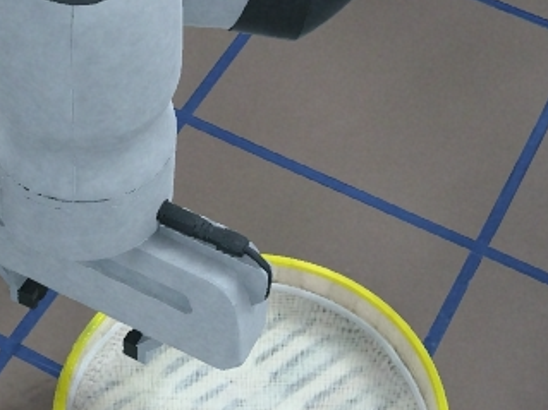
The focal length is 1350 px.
Query: If I'm looking through this camera, how far away is pixel (107, 151)?
Result: ~22.9 inches
Query: Estimate the distance between the camera and pixel (227, 146).
Result: ~40.4 inches
Query: Please determine whether pixel (432, 261) is closer to the camera than pixel (366, 390). Write 1 for yes and 0 for no.
Result: 0
Query: Depth comparison between pixel (186, 153) and pixel (155, 84): which is farther?
Result: Pixel (186, 153)
Query: how far is it pixel (186, 153) to pixel (155, 84)
Result: ~18.0 inches
Query: I want to know how far pixel (126, 201) is from the camera.
Result: ~24.0 inches
Query: How far apart, point to point, are pixel (126, 201) and pixel (107, 151)?
Result: ~1.4 inches
Query: Could you tell me how far apart pixel (366, 390) and pixel (227, 146) really are?
Result: ~11.1 inches
